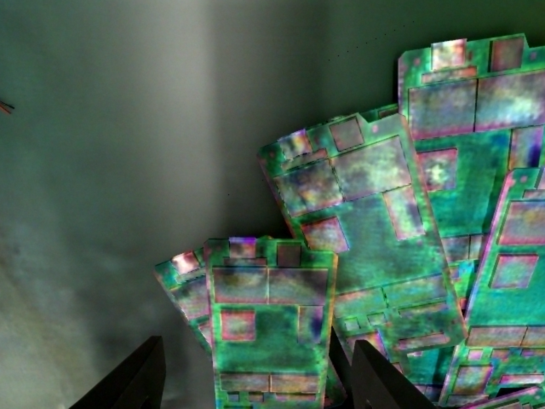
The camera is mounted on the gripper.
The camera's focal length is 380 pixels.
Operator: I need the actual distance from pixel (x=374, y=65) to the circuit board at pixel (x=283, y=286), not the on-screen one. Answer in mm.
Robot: roughly 67 mm
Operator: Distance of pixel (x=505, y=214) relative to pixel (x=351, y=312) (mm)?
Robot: roughly 52 mm
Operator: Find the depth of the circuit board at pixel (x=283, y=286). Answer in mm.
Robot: roughly 115 mm
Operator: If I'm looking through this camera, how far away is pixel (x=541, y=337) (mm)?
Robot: roughly 124 mm
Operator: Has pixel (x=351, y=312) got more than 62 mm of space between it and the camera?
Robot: yes
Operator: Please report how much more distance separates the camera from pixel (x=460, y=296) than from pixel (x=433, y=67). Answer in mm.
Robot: roughly 28 mm
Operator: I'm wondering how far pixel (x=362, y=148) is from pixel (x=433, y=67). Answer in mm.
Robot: roughly 25 mm
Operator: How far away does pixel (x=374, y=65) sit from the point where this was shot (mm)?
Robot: roughly 99 mm
